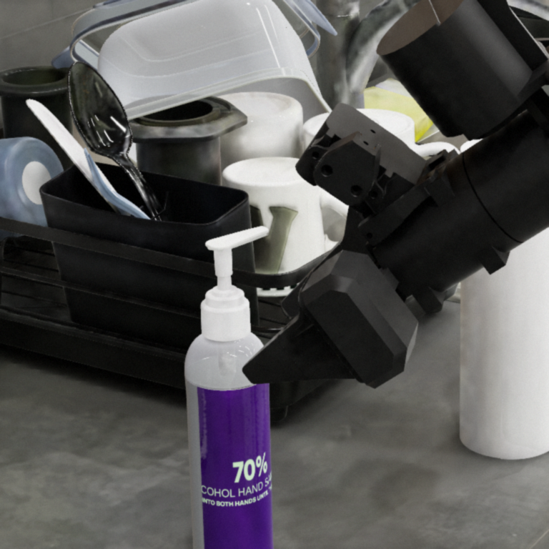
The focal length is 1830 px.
which farther the serving spoon seen at (x=97, y=101) vs the point at (x=293, y=313): The serving spoon seen at (x=97, y=101)
range to the point at (x=213, y=159): 137 cm
closer one (the point at (x=12, y=540), the point at (x=525, y=43)): The point at (x=525, y=43)
Euclidean distance the point at (x=410, y=121) to the serving spoon seen at (x=97, y=101): 25 cm
the point at (x=520, y=224) distance from viewpoint: 93 cm
